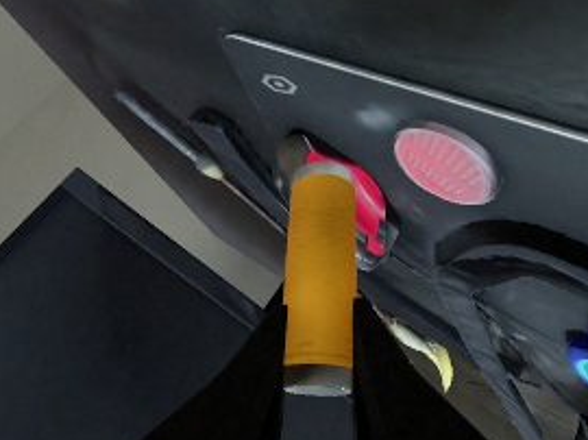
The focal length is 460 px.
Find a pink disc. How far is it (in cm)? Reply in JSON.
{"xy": [454, 157], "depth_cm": 20.3}
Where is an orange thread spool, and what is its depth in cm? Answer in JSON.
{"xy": [316, 245], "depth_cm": 11.3}
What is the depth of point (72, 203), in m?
0.365
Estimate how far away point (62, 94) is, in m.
1.466
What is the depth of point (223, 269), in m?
0.952
